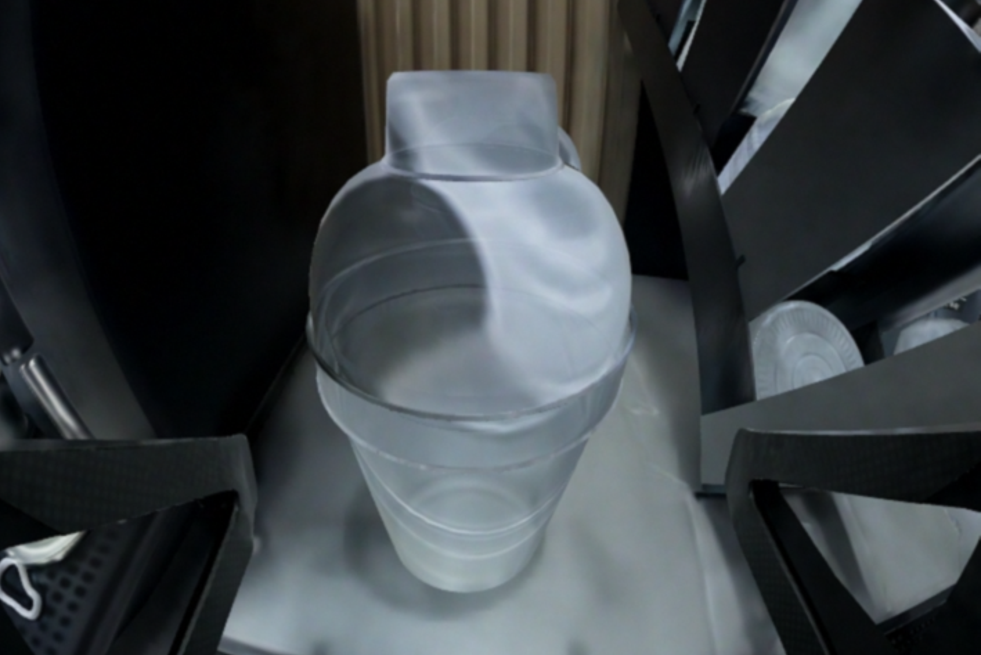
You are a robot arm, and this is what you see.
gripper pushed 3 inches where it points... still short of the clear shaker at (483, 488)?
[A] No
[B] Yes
A
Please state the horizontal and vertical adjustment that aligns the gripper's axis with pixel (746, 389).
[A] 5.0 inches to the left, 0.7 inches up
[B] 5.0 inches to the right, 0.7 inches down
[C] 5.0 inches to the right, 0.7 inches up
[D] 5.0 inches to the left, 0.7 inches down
B
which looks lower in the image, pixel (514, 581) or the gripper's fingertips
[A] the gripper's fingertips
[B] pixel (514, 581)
B
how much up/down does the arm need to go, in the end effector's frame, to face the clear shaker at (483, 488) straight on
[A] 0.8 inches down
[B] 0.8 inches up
A
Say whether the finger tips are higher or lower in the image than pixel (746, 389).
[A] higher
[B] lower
B
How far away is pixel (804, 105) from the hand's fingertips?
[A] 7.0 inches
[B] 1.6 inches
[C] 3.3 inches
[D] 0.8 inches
A
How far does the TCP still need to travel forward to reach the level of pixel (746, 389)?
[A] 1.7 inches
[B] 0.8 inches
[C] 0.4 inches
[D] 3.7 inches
D
